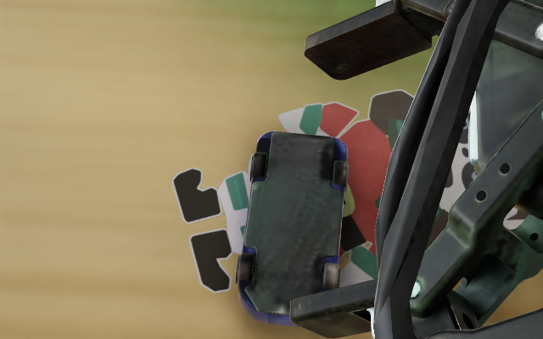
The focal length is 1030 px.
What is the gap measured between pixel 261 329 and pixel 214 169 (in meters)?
0.06

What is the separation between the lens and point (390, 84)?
394 mm

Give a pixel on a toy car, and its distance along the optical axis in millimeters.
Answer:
(300, 213), 342 millimeters

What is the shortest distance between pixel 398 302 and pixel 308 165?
20.7cm

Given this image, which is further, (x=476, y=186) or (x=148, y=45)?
(x=148, y=45)

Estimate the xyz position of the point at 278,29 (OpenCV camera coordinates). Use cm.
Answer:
(0.3, -5.5, 40.5)

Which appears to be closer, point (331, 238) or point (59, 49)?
point (331, 238)

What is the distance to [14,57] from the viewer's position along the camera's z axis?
39.6cm

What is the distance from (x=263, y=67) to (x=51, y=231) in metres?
0.10

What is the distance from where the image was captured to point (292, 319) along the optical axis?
11.61 inches

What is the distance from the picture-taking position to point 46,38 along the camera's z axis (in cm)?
40.1

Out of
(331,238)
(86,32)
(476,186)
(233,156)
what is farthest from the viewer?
(86,32)

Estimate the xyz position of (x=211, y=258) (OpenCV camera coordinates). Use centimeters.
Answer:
(-2.1, 3.1, 35.8)

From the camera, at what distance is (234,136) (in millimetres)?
381

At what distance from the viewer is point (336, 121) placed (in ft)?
1.26

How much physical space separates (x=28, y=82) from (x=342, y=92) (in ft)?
0.39

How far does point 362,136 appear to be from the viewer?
382 mm

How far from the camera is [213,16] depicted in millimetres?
407
